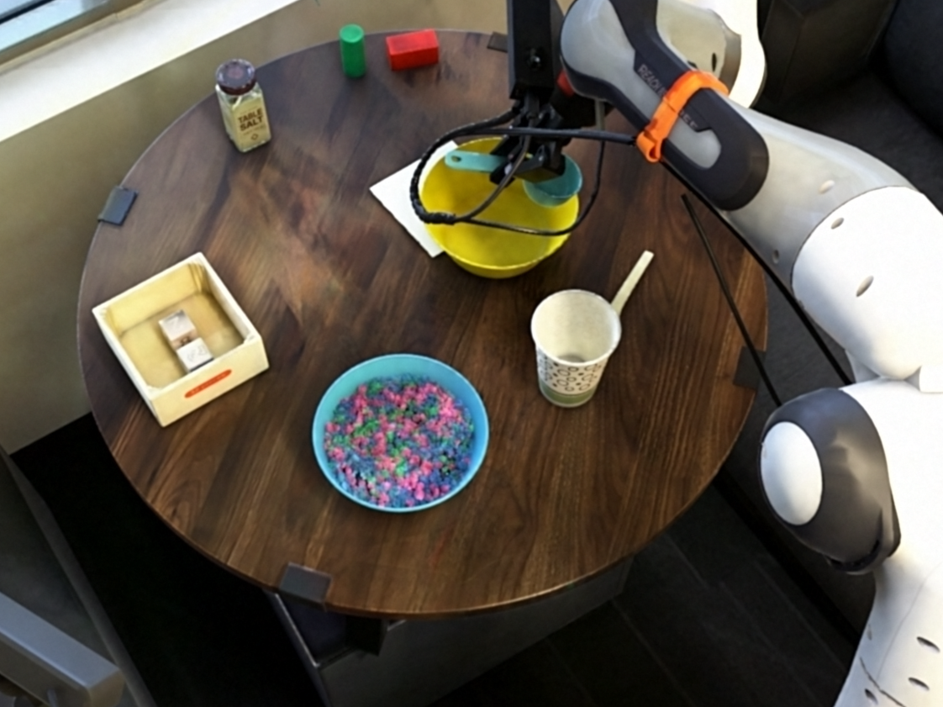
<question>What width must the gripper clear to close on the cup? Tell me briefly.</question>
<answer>Somewhere near 0.08 m.</answer>
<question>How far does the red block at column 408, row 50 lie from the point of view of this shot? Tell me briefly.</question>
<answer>Approximately 1.54 m.</answer>
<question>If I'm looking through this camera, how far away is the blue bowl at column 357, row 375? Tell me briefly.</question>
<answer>Approximately 1.30 m.</answer>
